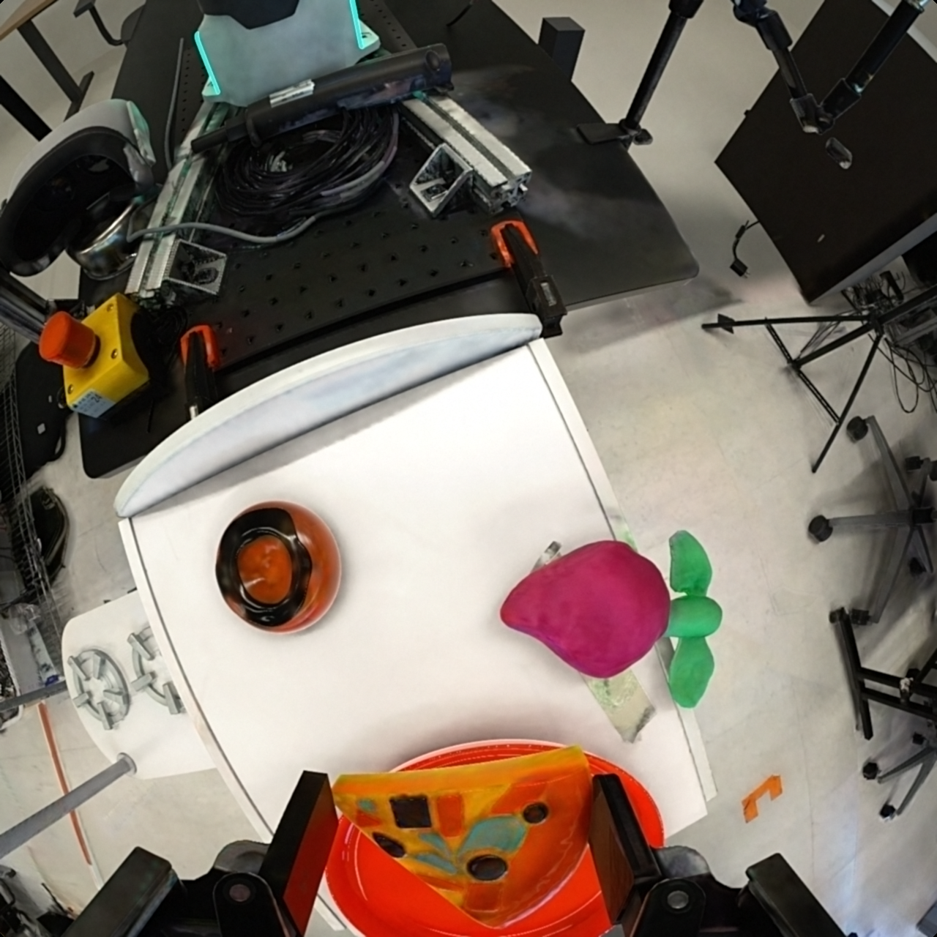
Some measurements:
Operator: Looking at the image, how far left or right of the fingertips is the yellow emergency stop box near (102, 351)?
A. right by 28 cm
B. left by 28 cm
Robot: B.
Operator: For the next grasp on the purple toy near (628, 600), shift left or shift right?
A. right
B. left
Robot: A.
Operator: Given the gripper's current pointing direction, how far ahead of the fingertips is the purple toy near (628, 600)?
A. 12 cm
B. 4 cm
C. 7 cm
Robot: C.
